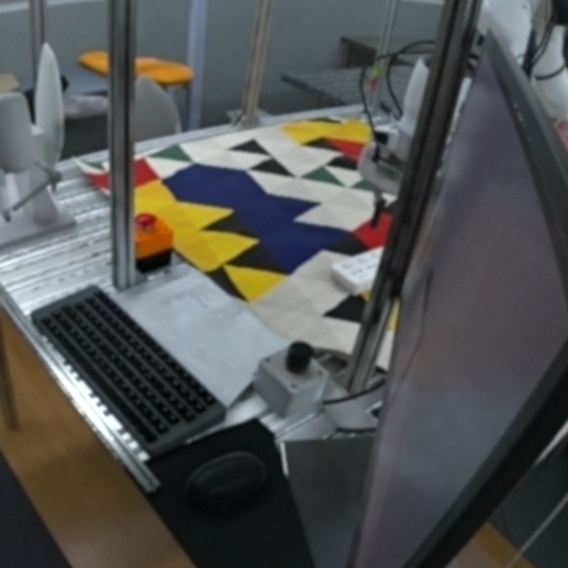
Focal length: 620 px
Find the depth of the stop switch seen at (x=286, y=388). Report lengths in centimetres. About 82.2 centimeters
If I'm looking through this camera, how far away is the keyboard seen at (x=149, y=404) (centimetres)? About 80.5 centimeters
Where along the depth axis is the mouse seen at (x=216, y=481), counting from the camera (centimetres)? About 68.9 centimeters
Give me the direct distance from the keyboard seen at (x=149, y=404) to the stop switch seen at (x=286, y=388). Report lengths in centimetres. About 18.5 centimeters
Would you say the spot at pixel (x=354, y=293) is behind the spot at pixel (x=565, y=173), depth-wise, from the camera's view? Yep
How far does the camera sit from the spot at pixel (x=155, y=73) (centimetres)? About 221.2 centimeters
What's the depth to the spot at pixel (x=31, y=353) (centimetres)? About 190.1 centimeters
